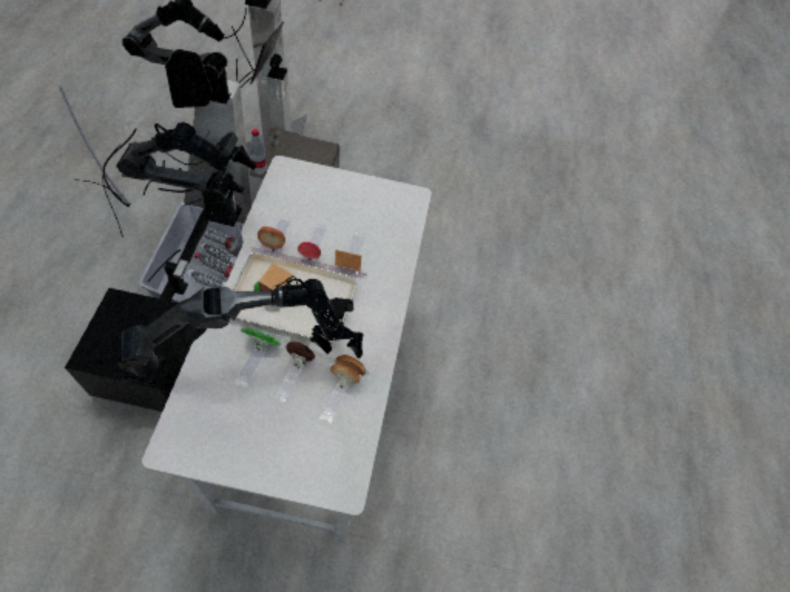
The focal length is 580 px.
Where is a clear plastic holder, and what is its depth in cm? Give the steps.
Location: (255, 355)
Edges: (240, 386), (262, 340)
Apparent size = sqrt((262 - 240)**2 + (386 - 340)**2) = 51 px
Real size ~ 14.4 cm
Distance = focal length * real size / apparent size = 580 * 14.4 / 51 = 163.8 cm
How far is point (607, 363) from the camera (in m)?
2.711
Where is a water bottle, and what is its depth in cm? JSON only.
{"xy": [258, 144], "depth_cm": 238.3}
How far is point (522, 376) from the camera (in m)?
2.625
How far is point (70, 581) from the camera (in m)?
2.017
